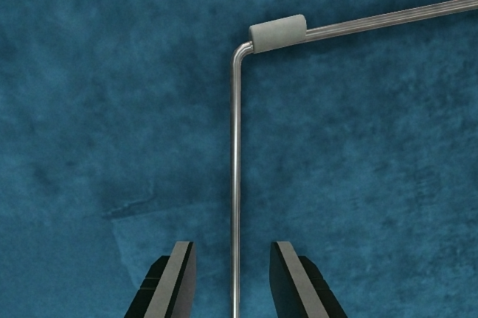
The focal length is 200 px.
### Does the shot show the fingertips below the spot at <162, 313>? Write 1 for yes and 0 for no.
0

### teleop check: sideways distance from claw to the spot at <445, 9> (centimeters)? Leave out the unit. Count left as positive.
-8.1

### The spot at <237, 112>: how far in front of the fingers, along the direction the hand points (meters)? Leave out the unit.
0.019

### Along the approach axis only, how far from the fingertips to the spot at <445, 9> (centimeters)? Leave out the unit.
2.2

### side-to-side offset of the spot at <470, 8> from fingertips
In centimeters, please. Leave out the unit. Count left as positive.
-9.2

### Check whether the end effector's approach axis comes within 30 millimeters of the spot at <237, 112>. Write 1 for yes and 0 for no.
0

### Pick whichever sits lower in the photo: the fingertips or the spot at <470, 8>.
the fingertips

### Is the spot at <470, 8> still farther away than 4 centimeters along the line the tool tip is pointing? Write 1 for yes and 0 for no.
0

